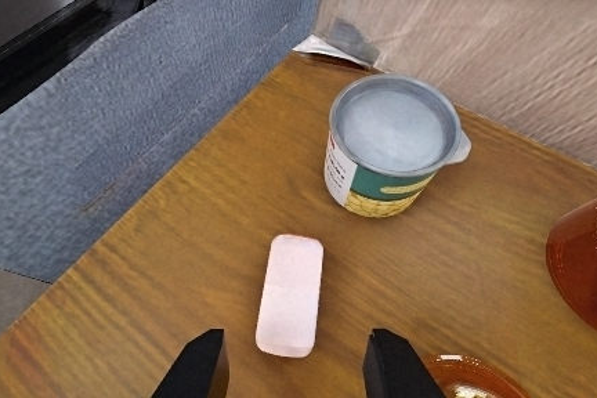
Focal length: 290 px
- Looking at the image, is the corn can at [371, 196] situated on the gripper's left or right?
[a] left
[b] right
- b
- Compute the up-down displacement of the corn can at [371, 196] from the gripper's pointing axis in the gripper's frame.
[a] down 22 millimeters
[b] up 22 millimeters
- b
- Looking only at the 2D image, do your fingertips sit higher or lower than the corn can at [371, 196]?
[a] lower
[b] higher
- a
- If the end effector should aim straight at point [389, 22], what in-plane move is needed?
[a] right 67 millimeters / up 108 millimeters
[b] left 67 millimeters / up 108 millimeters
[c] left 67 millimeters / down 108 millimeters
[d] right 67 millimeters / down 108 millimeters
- a
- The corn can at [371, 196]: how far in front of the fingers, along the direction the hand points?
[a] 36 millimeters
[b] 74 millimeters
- b
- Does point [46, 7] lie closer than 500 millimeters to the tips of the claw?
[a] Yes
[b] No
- a
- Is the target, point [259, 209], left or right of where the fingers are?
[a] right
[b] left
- b
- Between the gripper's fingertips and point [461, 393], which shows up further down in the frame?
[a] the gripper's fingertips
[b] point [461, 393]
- b
